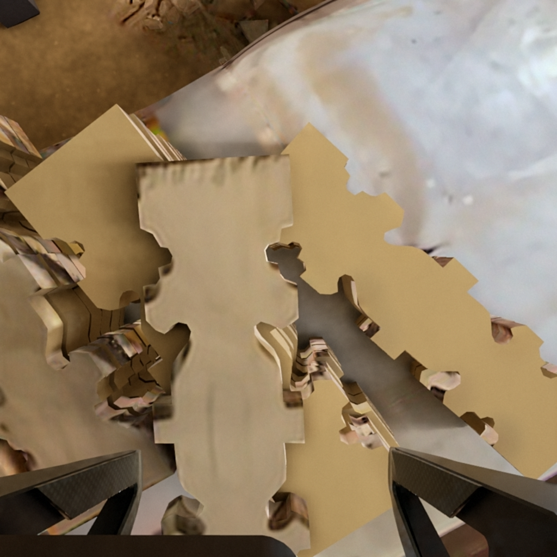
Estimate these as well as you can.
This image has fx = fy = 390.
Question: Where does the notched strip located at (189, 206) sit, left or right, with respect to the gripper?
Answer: Left.

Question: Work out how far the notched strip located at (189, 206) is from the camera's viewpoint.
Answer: 6.4 inches.

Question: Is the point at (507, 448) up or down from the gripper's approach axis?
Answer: Down.

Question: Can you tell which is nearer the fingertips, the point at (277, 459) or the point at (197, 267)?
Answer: The point at (277, 459).

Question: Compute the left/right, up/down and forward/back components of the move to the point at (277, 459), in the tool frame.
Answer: 0.1 inches right; 0.7 inches down; 1.6 inches forward.

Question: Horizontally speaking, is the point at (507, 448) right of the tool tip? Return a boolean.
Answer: True

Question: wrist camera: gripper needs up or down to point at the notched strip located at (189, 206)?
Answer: Up.

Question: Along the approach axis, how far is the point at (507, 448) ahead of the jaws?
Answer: 3.3 inches.

